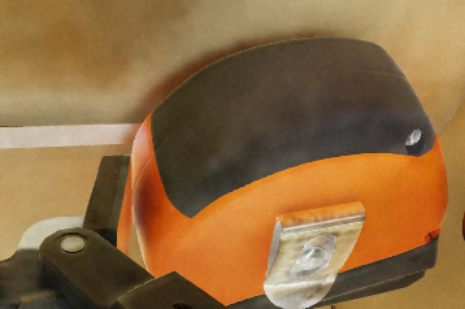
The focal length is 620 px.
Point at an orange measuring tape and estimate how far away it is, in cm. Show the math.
Location: (346, 148)
Edge pixels: (133, 212), (440, 142)
Size in pixels = √((440 - 133)² + (212 - 142)²) = 315 px
Real size ≈ 7.2 cm
Depth = focal length × real size / size in pixels = 620 × 7.2 / 315 = 14.2 cm
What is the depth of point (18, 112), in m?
0.164
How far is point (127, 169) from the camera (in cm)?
14.2
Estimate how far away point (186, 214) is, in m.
0.137
